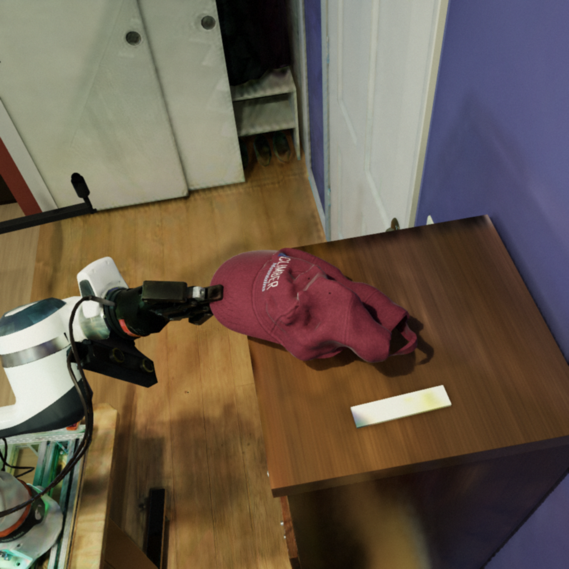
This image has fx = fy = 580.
Out of the surface at 106,525 and the maroon cap at 258,294, closest to the camera is the maroon cap at 258,294.
A string stretched from the surface at 408,272 to the surface at 508,211 would measure eighteen centimetres.
The camera sees the white rectangular block at 368,412 at a depth of seventy-three centimetres.
The camera is separated from the surface at 159,334 by two hundred sixty-three centimetres.
Of the surface at 387,114 and the surface at 251,528, the camera is closer to the surface at 387,114.
Relative to the camera, the surface at 405,403 sits at a depth of seventy-four centimetres.
The distance between the lens and the surface at 408,272 is eighty-seven centimetres.
